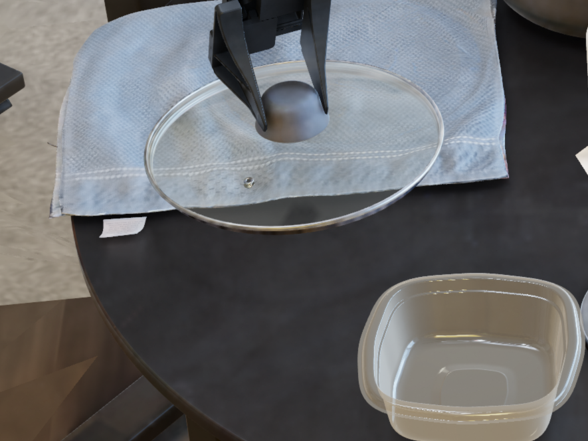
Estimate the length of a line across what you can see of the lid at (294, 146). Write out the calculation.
Actual size ≈ 26.7 cm
Opposite edges: (144, 165), (444, 128)
Size in pixels = √((444 - 144)² + (165 - 128)²) = 302 px
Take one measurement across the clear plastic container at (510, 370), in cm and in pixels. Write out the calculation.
Actual size ≈ 17.7 cm
Opposite edges: (357, 359), (583, 359)
Size in pixels = 583 - 357 = 226 px
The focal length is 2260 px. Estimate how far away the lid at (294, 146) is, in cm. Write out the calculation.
Distance from the camera = focal length × actual size / size in pixels = 2260 × 26.7 / 302 = 199.8 cm
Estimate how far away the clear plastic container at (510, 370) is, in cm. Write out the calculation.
Distance from the camera = focal length × actual size / size in pixels = 2260 × 17.7 / 226 = 177.0 cm
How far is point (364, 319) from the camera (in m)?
1.910
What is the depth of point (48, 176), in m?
3.379
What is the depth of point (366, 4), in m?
2.289
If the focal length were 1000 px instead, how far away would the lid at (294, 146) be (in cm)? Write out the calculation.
Distance from the camera = focal length × actual size / size in pixels = 1000 × 26.7 / 302 = 88.4 cm
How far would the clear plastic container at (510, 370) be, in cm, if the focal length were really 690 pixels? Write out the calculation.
Distance from the camera = focal length × actual size / size in pixels = 690 × 17.7 / 226 = 54.0 cm
